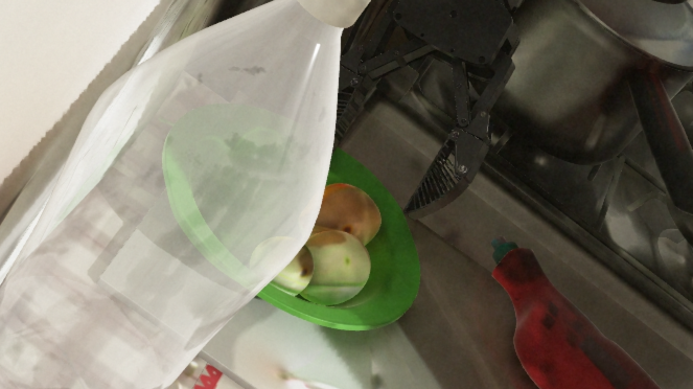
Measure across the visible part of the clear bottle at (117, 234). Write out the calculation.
Real size ≈ 10.0 cm
Edge pixels: (51, 193), (240, 309)
Apparent size = √((240 − 51)² + (309 − 193)²) = 222 px
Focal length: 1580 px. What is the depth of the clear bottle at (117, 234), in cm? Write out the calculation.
Depth = focal length × real size / apparent size = 1580 × 10.0 / 222 = 71.2 cm
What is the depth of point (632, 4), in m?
1.387
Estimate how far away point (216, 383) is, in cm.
99.4
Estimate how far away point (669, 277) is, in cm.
135.0
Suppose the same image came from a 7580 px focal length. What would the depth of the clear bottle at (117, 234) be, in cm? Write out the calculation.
Depth = focal length × real size / apparent size = 7580 × 10.0 / 222 = 341.4 cm
